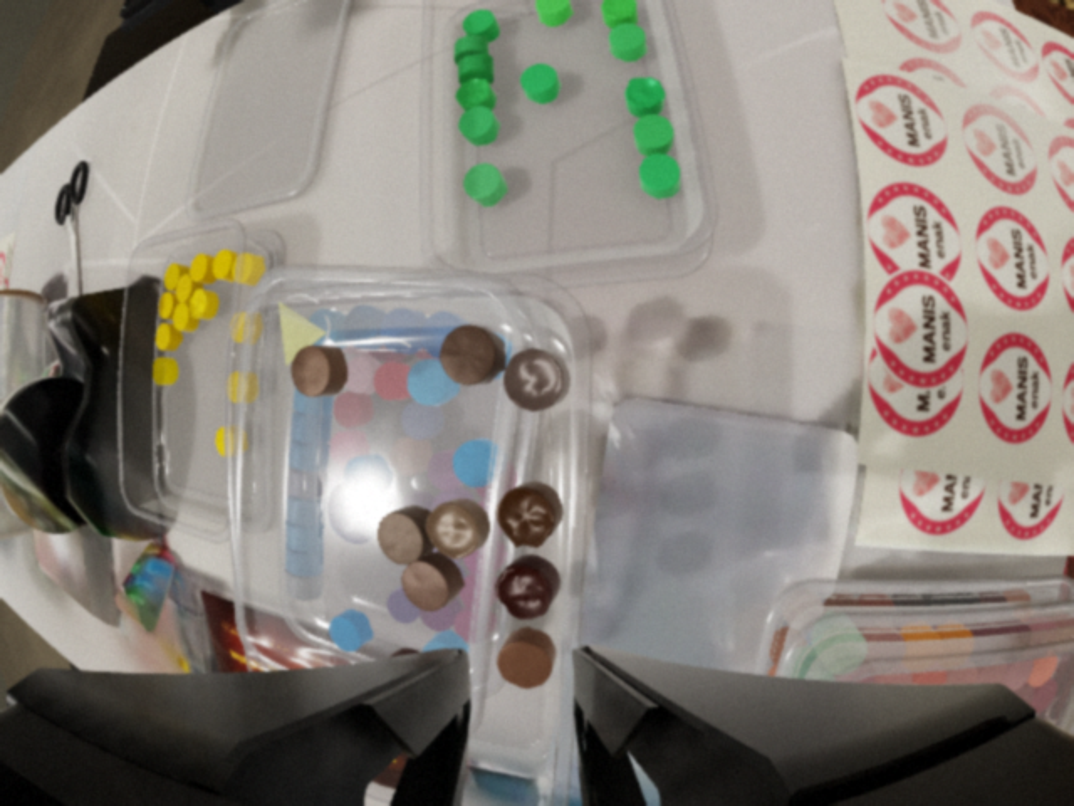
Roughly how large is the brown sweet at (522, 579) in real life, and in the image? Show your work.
Actual size ≈ 1.7 cm
Opposite edges: (508, 565), (548, 605)
Apparent size = √((548 − 508)² + (605 − 565)²) = 57 px
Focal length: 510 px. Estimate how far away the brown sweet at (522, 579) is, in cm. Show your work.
Distance from the camera = focal length × actual size ÷ apparent size = 510 × 1.7 ÷ 57 = 15.2 cm
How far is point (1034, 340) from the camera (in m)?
0.16
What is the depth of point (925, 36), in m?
0.17
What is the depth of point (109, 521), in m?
0.25
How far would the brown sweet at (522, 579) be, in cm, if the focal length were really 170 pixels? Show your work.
Distance from the camera = focal length × actual size ÷ apparent size = 170 × 1.7 ÷ 57 = 5.1 cm
